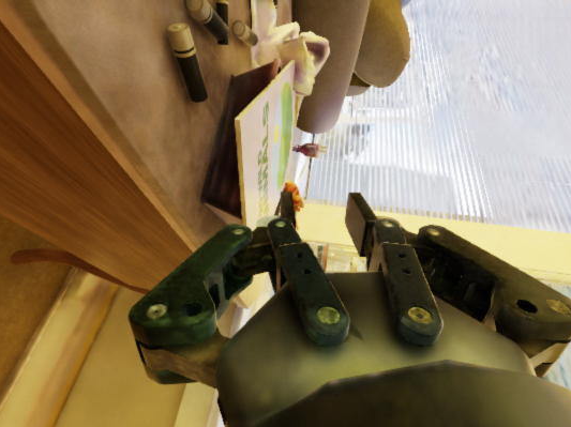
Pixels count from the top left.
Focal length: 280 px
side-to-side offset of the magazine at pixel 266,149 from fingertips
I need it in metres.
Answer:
left: 0.035
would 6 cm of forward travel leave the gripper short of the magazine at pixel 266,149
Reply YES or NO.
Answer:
YES.
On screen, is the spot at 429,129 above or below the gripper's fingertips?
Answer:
Above.
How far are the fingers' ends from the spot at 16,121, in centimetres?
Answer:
19.0
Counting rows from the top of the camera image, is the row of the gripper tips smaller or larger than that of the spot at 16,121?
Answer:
Larger.
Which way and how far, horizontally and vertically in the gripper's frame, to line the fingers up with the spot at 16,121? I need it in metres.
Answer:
left: 0.182; up: 0.046
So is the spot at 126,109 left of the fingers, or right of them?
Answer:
left
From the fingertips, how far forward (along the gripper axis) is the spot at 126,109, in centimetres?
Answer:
1.1
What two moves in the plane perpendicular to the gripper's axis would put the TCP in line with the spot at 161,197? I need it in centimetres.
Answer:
left: 11.0; down: 1.0
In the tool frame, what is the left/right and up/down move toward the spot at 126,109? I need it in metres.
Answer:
left: 0.105; up: 0.055
